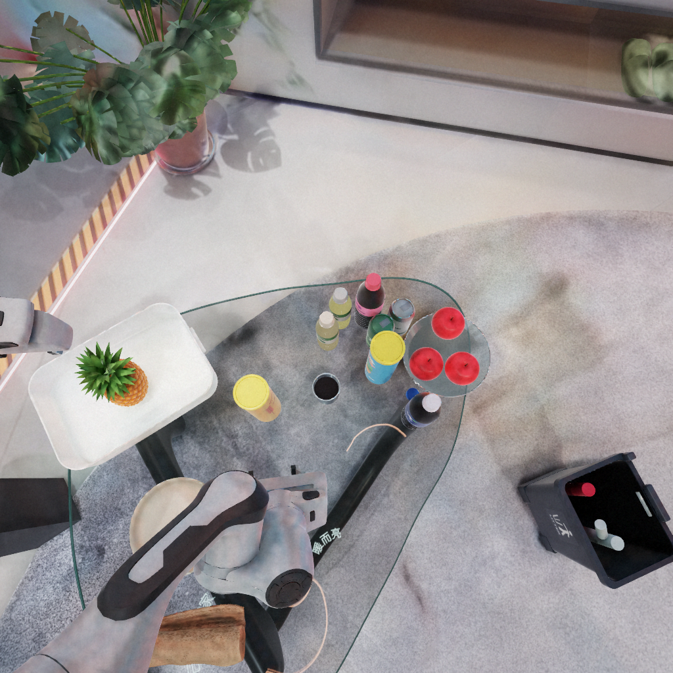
Work out how far the black litter bin at column 575, row 506 is from the camera's viewpoint. (Unit: mm) That's 1277 mm.
How much distance separates the camera from the brown half-cylinder at column 223, row 628 (mm)? Maybe 853 mm.
Estimate the distance from the camera to the potted plant at column 170, row 102. (Unit: mm) I'd say 1041 mm.
farther from camera: the red apple at column 454, row 319 or the pineapple at column 99, row 372? The red apple is farther.
Next: the surface at column 106, row 587 or the surface at column 560, row 248, which is closer to the camera? The closer one is the surface at column 106, row 587.
